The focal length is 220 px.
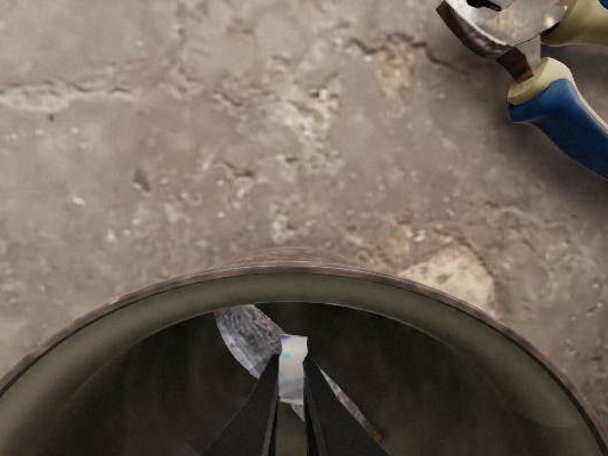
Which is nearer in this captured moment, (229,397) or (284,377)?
(284,377)

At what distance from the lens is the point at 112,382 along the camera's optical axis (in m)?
0.09

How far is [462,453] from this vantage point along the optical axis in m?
0.10

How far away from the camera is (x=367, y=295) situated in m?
0.05

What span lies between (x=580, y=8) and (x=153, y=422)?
0.939 feet

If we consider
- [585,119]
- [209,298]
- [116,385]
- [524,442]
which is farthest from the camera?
[585,119]

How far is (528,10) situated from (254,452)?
196mm

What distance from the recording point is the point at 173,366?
0.12m

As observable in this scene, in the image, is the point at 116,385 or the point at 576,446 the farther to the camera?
the point at 116,385

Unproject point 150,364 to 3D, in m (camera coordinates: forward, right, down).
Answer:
(0.110, -0.079, 0.069)

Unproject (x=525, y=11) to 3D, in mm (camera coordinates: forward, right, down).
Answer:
(107, 101, -100)

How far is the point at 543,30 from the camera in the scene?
10.9cm

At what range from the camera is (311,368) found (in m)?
0.09

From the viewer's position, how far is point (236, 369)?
125 mm

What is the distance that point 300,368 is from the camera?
3.69 inches

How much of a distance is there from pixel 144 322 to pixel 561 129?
19.3 cm

